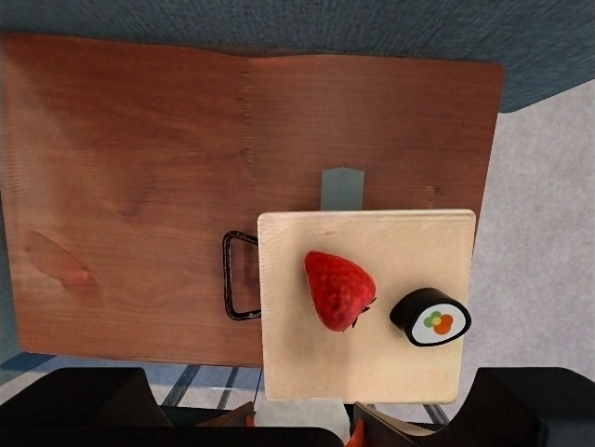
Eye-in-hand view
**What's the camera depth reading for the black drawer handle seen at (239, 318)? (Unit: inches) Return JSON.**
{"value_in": 8.7}

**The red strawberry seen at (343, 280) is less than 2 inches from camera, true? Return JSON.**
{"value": false}

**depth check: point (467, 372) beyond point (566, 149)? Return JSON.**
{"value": true}

